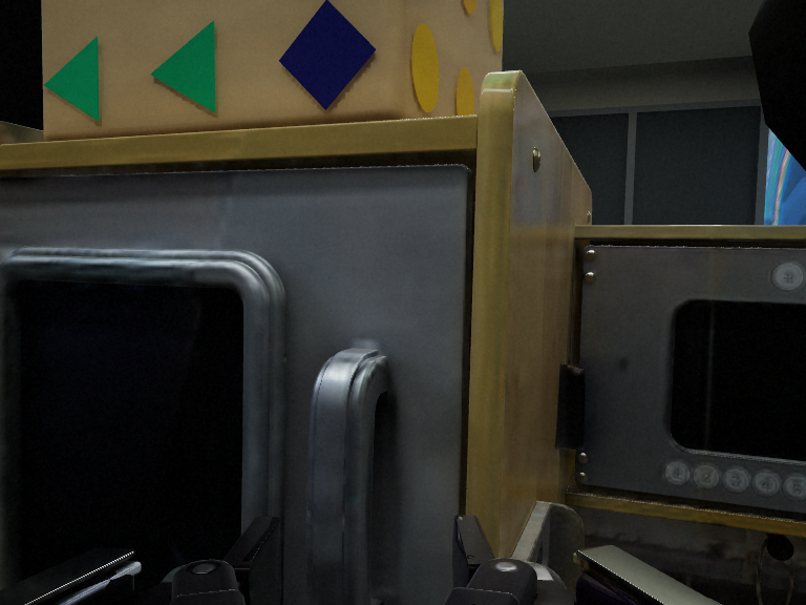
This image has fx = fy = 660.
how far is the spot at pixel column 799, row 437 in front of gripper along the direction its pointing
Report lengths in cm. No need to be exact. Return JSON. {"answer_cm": 22}
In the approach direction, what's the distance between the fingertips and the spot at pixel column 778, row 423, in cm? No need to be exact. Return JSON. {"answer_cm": 23}
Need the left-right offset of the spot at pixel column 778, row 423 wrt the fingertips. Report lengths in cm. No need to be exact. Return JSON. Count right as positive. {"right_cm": 24}
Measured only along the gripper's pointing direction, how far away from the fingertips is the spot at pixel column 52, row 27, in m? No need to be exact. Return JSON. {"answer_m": 0.12}
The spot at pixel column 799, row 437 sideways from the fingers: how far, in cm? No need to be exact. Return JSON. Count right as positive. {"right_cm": 25}
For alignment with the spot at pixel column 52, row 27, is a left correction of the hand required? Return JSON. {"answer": true}
